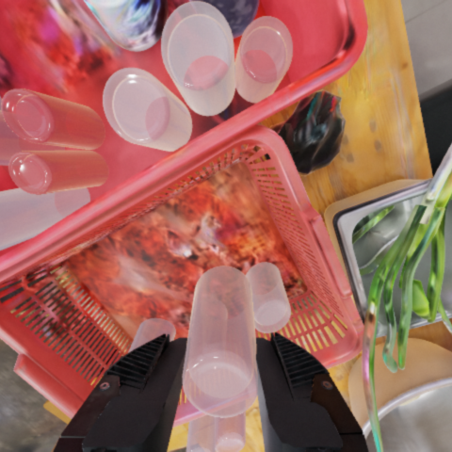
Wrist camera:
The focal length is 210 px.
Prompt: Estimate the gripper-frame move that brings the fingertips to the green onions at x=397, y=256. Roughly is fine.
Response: The hand-frame displacement from the fingertips to the green onions at x=397, y=256 is 19 cm right, 5 cm up and 7 cm forward.

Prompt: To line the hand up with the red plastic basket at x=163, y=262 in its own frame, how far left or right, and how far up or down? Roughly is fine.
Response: The alignment correction needed for the red plastic basket at x=163, y=262 in the gripper's frame is 10 cm left and 2 cm up.

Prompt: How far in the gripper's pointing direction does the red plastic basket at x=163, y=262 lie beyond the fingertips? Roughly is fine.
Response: The approach depth from the fingertips to the red plastic basket at x=163, y=262 is about 17 cm.

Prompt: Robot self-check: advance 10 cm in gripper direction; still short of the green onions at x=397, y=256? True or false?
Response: False

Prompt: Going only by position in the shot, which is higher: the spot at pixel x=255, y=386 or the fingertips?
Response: The fingertips are higher in the shot.

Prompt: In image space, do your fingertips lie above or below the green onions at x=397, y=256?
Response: In the photo, the fingertips are below the green onions at x=397, y=256.

